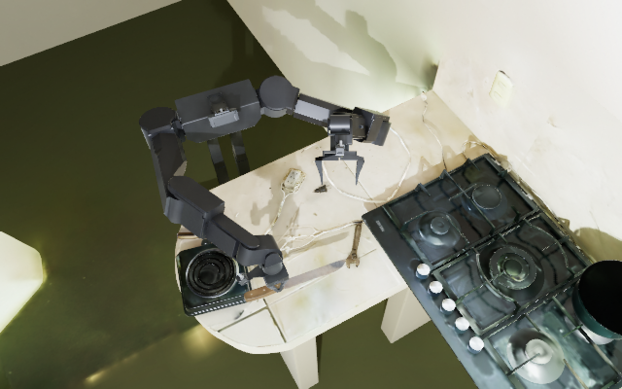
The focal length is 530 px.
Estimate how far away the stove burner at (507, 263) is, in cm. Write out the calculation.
Real size ≈ 13.8 cm
Endpoints: (495, 251), (529, 284)
Apparent size = √((529 - 495)² + (284 - 251)²) = 47 px
Distance = focal length · real size / apparent size = 530 · 13.8 / 47 = 155.6 cm
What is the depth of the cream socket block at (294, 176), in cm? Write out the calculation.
Real size ≈ 9.1 cm
Endpoints: (286, 191), (299, 169)
Apparent size = √((299 - 286)² + (191 - 169)²) = 26 px
Distance = focal length · real size / apparent size = 530 · 9.1 / 26 = 185.5 cm
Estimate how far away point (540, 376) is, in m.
1.460
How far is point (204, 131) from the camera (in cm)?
176.0
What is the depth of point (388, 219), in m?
1.757
